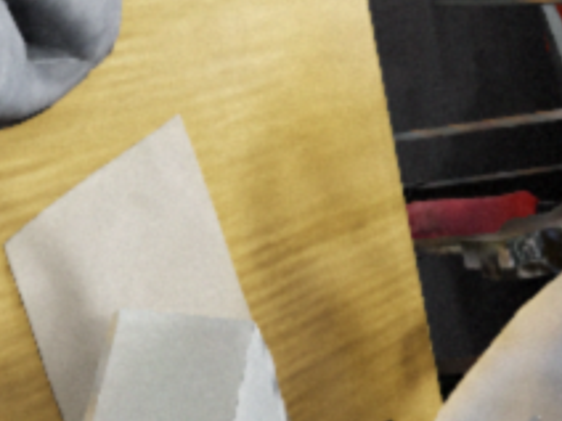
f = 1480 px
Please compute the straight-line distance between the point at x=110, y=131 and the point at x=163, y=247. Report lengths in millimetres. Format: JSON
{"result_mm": 42}
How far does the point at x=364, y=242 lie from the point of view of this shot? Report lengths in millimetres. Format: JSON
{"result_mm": 589}
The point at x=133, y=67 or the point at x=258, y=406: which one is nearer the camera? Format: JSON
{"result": "point at x=258, y=406"}
